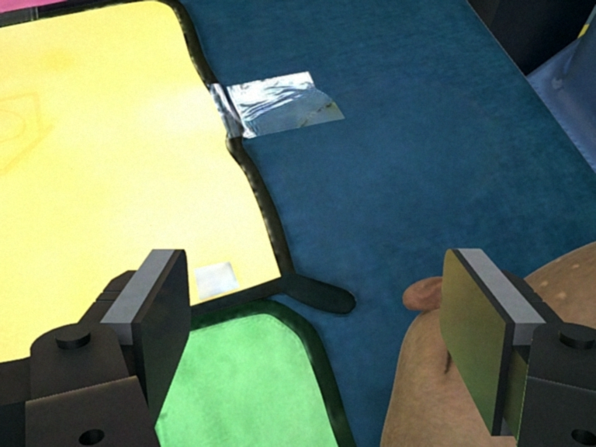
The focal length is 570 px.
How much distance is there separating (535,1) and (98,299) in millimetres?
651

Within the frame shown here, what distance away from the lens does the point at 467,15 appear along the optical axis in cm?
46.6

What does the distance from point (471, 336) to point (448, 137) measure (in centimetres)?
31.1

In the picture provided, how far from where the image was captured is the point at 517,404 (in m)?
0.091

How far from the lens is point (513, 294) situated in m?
0.101

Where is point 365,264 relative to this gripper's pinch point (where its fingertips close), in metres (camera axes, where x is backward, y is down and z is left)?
(-0.221, 0.010, -0.037)

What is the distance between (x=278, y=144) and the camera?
39.6 cm

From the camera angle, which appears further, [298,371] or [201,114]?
[201,114]

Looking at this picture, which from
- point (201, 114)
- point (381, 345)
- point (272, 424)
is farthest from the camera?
point (201, 114)

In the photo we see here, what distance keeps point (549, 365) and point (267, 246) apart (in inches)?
10.97

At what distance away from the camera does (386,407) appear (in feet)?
1.000

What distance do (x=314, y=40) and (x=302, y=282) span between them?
0.213 metres

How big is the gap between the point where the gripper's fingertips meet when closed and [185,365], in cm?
20.6

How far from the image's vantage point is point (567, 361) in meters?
0.079

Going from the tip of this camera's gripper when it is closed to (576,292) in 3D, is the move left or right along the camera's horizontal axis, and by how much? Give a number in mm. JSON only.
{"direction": "right", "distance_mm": 108}

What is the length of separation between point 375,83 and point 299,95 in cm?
5.9

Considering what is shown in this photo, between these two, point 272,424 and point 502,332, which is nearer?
point 502,332

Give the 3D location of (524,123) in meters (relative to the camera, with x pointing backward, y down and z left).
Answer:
(-0.407, -0.072, -0.163)

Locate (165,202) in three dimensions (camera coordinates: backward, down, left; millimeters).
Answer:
(-367, -13, 86)

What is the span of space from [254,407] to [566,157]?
0.270 metres

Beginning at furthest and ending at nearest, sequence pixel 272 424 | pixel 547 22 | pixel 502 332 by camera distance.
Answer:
pixel 547 22, pixel 272 424, pixel 502 332

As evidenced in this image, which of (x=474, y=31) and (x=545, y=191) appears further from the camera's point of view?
(x=474, y=31)

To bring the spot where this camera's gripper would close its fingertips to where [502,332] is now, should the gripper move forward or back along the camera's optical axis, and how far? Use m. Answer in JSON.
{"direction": "back", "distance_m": 0.035}

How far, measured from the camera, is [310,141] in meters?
0.397

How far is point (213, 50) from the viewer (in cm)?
44.3

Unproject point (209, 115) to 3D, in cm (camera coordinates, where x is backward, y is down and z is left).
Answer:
(-40.5, -7.8, 6.3)

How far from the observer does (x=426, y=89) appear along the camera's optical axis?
42.3 centimetres
